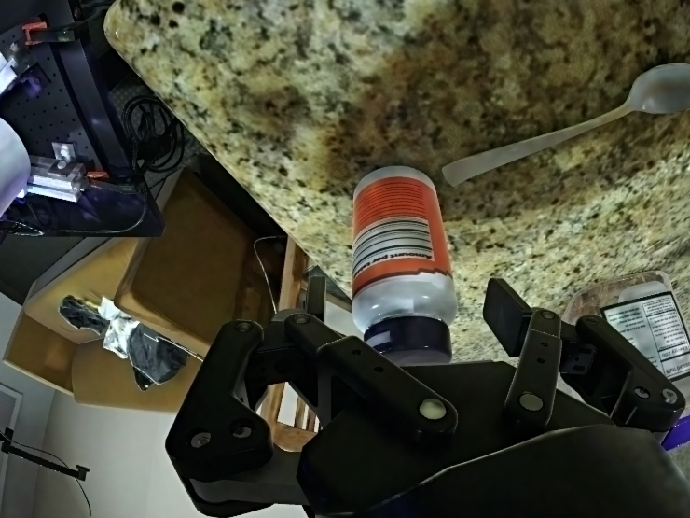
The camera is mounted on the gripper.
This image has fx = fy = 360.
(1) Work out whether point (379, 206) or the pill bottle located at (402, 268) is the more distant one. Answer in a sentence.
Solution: Comparing how far point (379, 206) and the pill bottle located at (402, 268) are from the camera, the farther is point (379, 206).
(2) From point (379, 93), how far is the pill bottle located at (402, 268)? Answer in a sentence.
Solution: The 3D distance between point (379, 93) and the pill bottle located at (402, 268) comes to 0.084 m.
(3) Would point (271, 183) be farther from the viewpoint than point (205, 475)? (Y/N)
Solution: Y
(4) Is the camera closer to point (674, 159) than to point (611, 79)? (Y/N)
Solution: N
